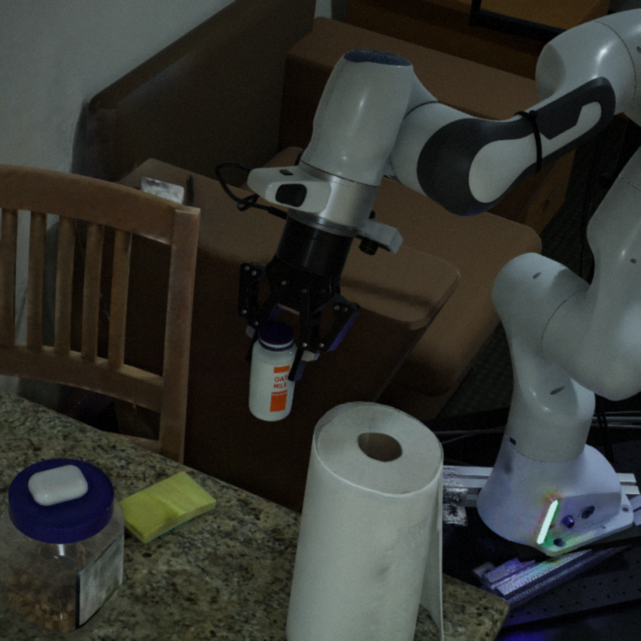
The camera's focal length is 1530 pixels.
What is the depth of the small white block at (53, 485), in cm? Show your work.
Actual size ≈ 5.9 cm
Edges: (30, 492), (84, 478)
Apparent size = √((84 − 30)² + (492 − 478)²) = 56 px
Depth = focal length × actual size / apparent size = 1530 × 5.9 / 56 = 161.2 cm
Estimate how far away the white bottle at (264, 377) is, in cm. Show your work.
Actual size ≈ 4.3 cm
Edges: (250, 377), (288, 379)
Apparent size = √((288 − 250)² + (379 − 377)²) = 38 px
Depth = focal length × actual size / apparent size = 1530 × 4.3 / 38 = 173.1 cm
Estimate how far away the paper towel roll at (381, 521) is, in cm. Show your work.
Actual size ≈ 15.0 cm
Edges: (300, 521), (442, 521)
Apparent size = 442 − 300 = 142 px
Depth = focal length × actual size / apparent size = 1530 × 15.0 / 142 = 161.6 cm
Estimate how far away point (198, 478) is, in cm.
193.7
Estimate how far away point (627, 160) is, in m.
2.193
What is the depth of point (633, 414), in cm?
249.4
